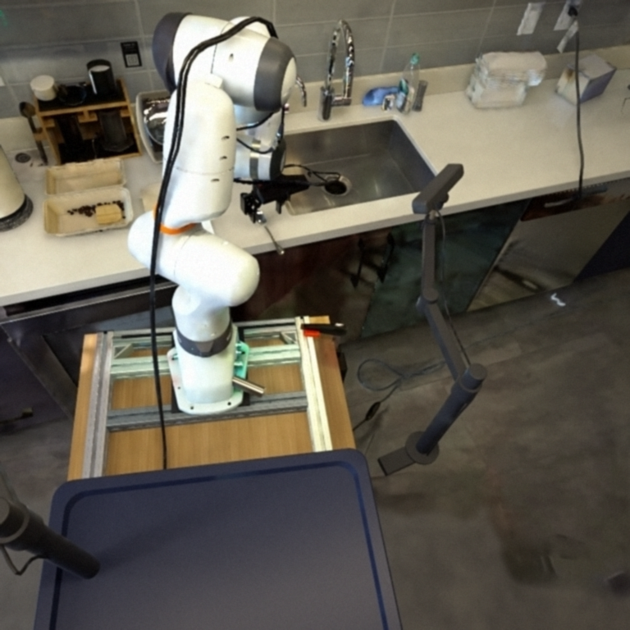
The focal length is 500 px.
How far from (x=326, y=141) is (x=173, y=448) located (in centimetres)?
127.7

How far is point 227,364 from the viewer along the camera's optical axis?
1.080 meters

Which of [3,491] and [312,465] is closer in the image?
[3,491]

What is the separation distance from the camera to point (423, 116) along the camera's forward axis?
1.904 meters

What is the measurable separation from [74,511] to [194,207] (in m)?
0.529

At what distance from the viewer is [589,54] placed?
210.7 cm

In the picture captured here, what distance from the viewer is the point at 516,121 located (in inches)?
76.27

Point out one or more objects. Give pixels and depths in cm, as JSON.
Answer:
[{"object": "takeout container", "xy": [110, 179], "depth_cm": 155.7}, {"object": "dish soap bottle", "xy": [408, 93], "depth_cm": 182.5}, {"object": "large faucet spout", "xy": [349, 84], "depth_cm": 151.5}]

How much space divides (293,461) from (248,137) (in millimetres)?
709

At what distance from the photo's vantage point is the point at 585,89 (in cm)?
198.0

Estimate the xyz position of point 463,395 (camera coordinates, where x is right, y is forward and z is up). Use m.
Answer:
(0.257, 0.872, -0.140)

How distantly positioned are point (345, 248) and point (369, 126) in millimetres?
552

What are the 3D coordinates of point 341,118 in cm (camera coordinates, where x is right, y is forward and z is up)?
(9.8, 185.3, 72.1)

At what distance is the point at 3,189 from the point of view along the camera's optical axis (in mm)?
1340

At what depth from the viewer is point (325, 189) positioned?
188.5cm

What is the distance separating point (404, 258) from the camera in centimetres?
183.3

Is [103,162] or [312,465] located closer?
[312,465]
